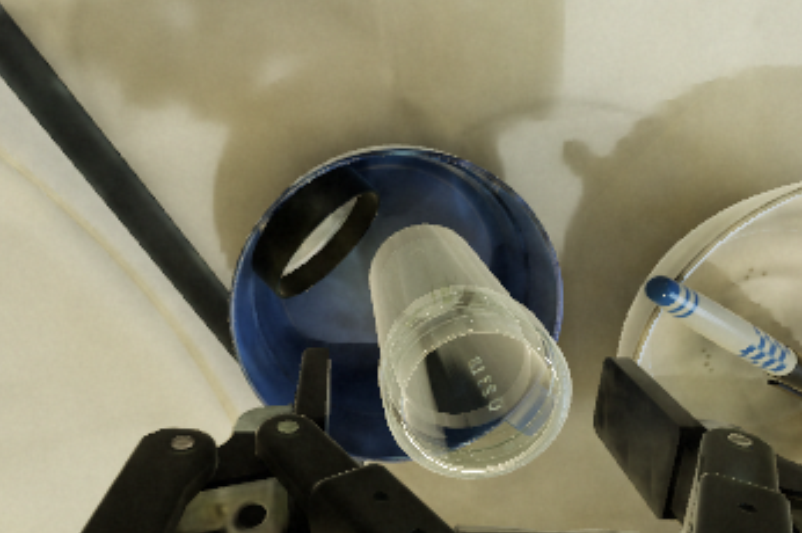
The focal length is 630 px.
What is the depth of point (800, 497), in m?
0.11
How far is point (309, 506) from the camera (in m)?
0.10
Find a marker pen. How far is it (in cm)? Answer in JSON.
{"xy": [738, 334], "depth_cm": 20.4}
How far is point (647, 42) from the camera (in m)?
0.23
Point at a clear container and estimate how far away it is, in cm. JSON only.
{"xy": [462, 374], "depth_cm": 20.2}
